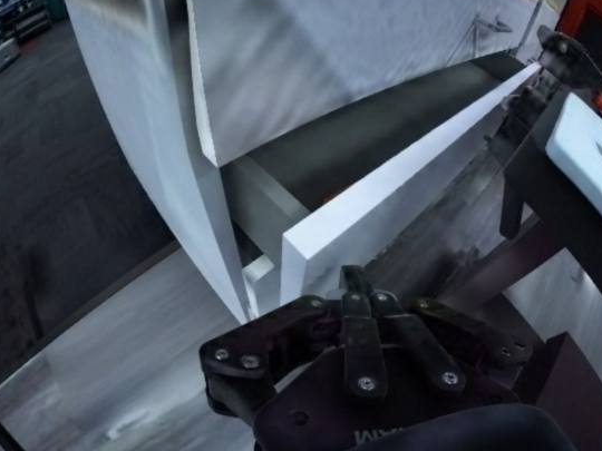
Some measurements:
1. I need to know which is nearer the camera, the surface at (8, 349) or the surface at (434, 43).
The surface at (434, 43)
2. Assess if the surface at (299, 254) is at a larger distance from the camera than the surface at (134, 354).
No
3. In this photo, does the surface at (290, 394) lie less than 3 cm from the point the shot was taken from?
No
4. how far away is the surface at (91, 159) from the surface at (134, 354)
90.3 cm
5. Can you tell how far the surface at (399, 140) is from the camera?
34.1 cm
